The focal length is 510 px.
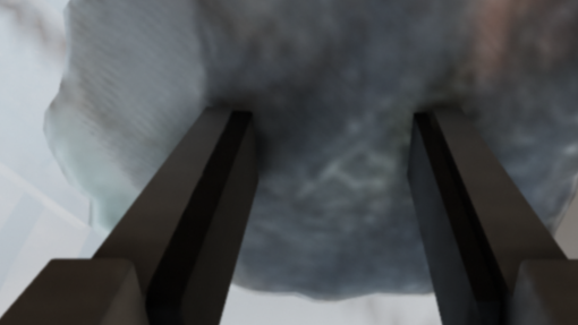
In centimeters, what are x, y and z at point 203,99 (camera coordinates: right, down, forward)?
(-1.3, -1.0, 8.0)

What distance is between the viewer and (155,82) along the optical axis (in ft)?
0.264

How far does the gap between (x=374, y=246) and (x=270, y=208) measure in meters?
0.022

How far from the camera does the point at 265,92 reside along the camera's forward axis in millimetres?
77

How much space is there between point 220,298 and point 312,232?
1.52 inches

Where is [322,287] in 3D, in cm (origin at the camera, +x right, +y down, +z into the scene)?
(0.7, 2.6, 10.5)

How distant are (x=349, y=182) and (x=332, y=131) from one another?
11 millimetres

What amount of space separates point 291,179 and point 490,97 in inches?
1.32

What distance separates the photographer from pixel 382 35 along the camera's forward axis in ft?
0.230

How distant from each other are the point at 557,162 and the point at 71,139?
0.271 ft

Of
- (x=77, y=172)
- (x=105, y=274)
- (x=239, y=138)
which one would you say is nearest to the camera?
(x=105, y=274)

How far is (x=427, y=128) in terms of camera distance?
0.233 feet

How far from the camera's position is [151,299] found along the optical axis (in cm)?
4.3

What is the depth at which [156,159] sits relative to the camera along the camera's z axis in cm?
8.6

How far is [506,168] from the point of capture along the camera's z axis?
0.272 ft

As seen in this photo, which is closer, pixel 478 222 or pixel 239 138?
pixel 478 222

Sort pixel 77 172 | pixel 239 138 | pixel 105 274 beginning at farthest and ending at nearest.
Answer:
pixel 77 172 > pixel 239 138 > pixel 105 274

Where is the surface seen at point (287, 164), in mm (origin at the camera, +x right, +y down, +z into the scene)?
(0, 0, 82)

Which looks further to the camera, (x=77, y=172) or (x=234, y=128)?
(x=77, y=172)

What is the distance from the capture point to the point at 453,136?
0.220ft

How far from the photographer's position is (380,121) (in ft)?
0.254

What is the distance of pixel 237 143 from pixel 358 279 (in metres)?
0.047

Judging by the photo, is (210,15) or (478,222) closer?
(478,222)
